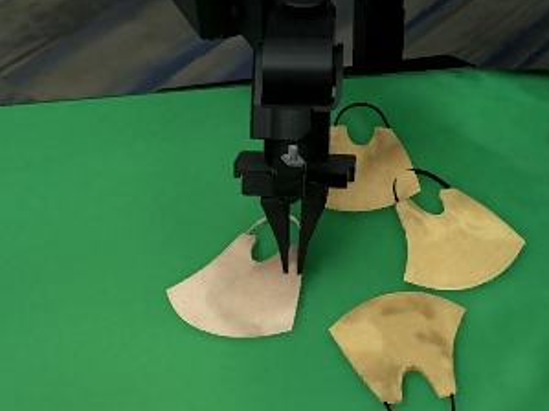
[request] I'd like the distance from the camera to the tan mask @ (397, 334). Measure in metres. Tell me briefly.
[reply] Close to 1.099 meters.
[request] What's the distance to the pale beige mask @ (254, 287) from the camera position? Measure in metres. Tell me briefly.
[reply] The depth is 1.141 meters.
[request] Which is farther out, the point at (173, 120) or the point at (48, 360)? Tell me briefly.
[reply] That's the point at (173, 120).
